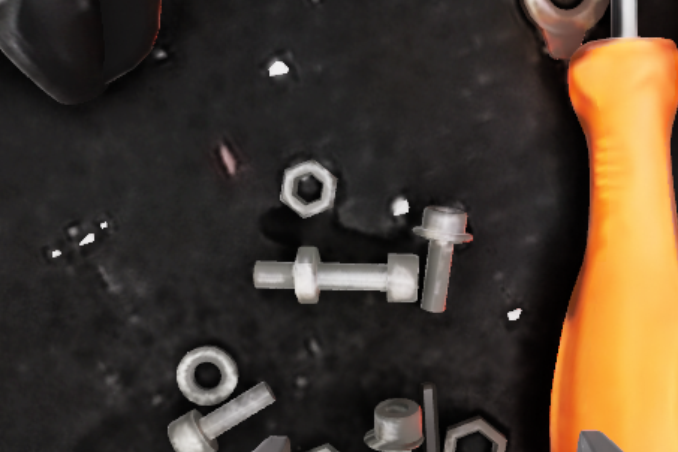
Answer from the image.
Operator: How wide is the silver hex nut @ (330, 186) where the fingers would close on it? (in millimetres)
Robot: 12 millimetres
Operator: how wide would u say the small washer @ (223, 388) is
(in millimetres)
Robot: 12 millimetres
